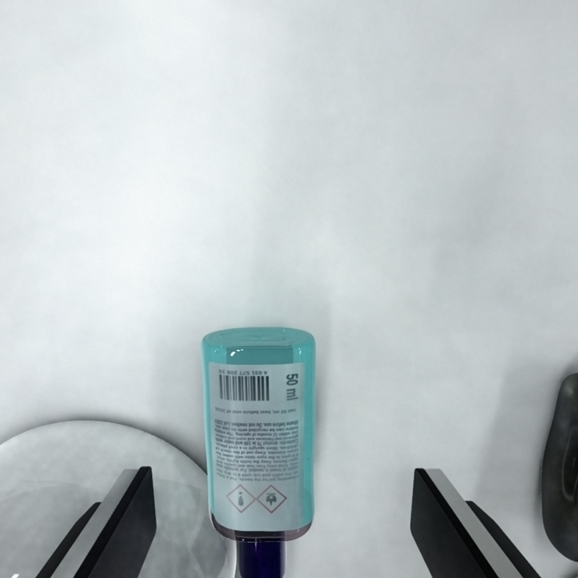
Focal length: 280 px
### How far ahead of your fingertips is the turquoise bottle located at (x=278, y=401), counting only the way the gripper faces (centimetres)? A rough figure will do. Just the number.
2

### The turquoise bottle located at (x=278, y=401) is the target. How far do I shift sideways and vertically to align (centimetres)? A rough figure will do. Just the number. Count right and up as positive.
[0, 1]

### Which way is the surface at (x=56, y=61), left or right of the gripper jaws?
left

### From the wrist cam's point of view, where is the surface at (x=231, y=567) relative to the gripper's aim, horizontally and vertically (centimetres)? A rough figure will do. Just the number. Count right and up as positive.
[-2, -9]

### Estimate depth: the surface at (x=56, y=61). (in centimetres) A rough figure will do. Just the number.
12

